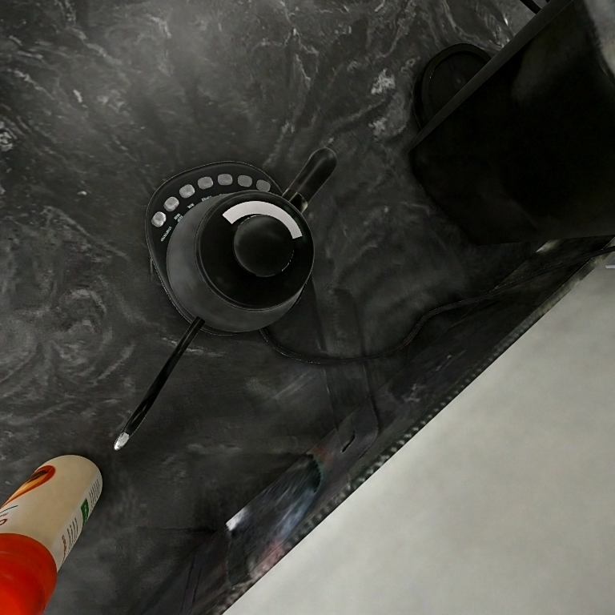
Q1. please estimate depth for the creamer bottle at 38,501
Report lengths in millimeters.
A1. 301 mm

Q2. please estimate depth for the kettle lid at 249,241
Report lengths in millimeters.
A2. 203 mm

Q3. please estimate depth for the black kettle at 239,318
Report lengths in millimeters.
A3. 282 mm

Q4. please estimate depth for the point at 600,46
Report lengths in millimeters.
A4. 227 mm

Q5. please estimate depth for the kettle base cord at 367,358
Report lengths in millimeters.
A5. 467 mm

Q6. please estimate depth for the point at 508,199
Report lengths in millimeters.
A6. 388 mm

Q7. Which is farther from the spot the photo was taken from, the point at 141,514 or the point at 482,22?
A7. the point at 482,22

